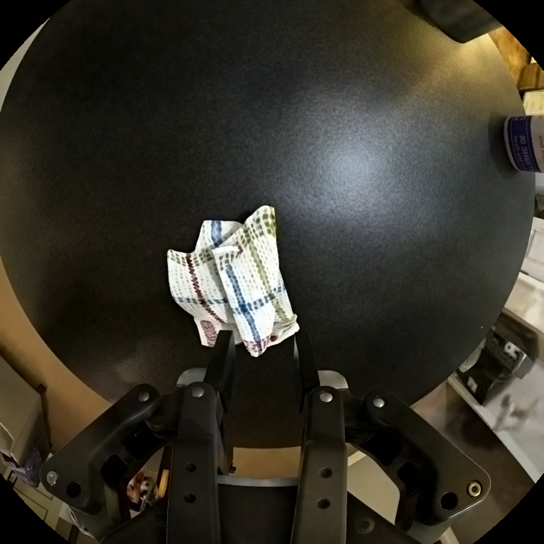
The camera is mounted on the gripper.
> Check whether the white checkered cloth at pixel (255,304) lies at a greater depth than the surface at (440,220). Write 1 for yes and 0 for no.
0
> How far off is the surface at (72,299) from whoever took this picture?
23.5 centimeters.
> Work out how far the surface at (440,220) is from the white checkered cloth at pixel (255,304).
Around 26.6 centimeters, point to point.
> Is the surface at (42,171) nearer the camera than the surface at (508,176), or is it the reverse?
Going with the surface at (42,171).
> What's the distance to the surface at (329,161) from the camera position?
About 21.9 centimeters from the camera.
> The surface at (362,440) closer than 4 centimeters to the lens? Write 1 for yes and 0 for no.
0
